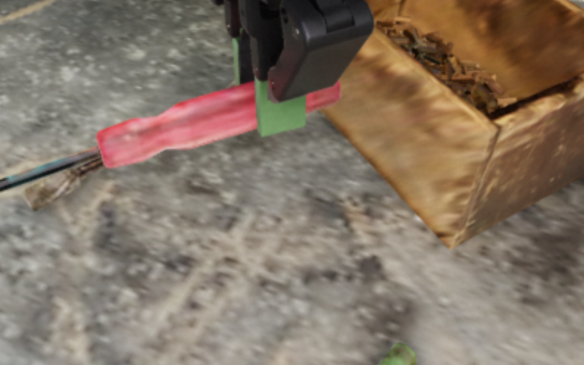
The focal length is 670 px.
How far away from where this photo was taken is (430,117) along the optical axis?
0.342 m

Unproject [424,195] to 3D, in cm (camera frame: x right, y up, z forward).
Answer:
(7.2, -0.7, 37.4)

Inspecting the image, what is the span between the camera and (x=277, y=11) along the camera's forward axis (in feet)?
0.910

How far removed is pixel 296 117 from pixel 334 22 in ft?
0.325

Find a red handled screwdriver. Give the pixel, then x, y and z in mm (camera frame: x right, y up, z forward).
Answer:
(203, 127), at (-42, 26, 317)

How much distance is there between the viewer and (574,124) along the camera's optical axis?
0.350 m

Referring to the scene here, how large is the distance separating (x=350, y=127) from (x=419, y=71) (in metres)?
0.087

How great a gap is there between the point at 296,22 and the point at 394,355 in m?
0.168

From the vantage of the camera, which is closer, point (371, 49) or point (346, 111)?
point (371, 49)

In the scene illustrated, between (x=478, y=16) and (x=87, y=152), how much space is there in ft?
0.867

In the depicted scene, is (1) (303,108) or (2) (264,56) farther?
(1) (303,108)

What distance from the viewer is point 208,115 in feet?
1.042

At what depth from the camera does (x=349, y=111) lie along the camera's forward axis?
0.410 m

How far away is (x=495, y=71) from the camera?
1.455ft

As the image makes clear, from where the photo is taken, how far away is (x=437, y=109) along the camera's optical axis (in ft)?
1.097

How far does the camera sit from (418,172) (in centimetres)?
37.1

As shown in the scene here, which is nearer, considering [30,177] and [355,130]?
[30,177]

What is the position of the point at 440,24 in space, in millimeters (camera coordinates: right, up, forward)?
(101, 109, 467)
